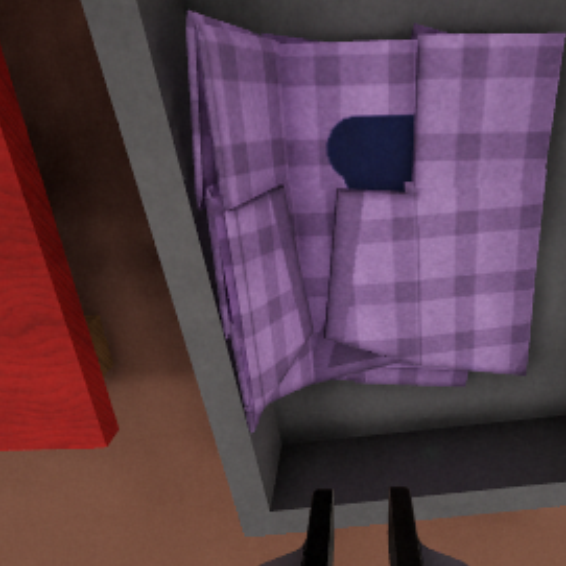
Give me the depth of the spot at pixel (372, 548). Measure in metres. Reply in plain English. -> Approximately 0.408 m.
Of the spot at pixel (168, 201) and the spot at pixel (318, 558), which one is farther from the camera? Reply in plain English. -> The spot at pixel (168, 201) is farther.
So how far away from us is the spot at pixel (274, 105) in this picture? Measure in metres. Reply in plain English. -> I'd say 0.290 m.
How far are the spot at pixel (274, 105) and the spot at pixel (372, 548) from each other? Measure in metres. Reply in plain English. -> About 0.373 m.
what is distance of the spot at pixel (516, 487) to the camera
Measure in metres. Reply in plain English. -> I'd estimate 0.280 m.
how far between the spot at pixel (138, 318) and the spot at pixel (318, 558)
Measure in metres. Reply in plain English. -> Straight line: 0.278 m.
What distance separates the spot at pixel (138, 318) from the camera? Measure in metres. Reply in plain English. -> Somewhere near 0.364 m.
Is the spot at pixel (454, 234) out past 0.5 m from the camera? Answer yes or no. -> No.
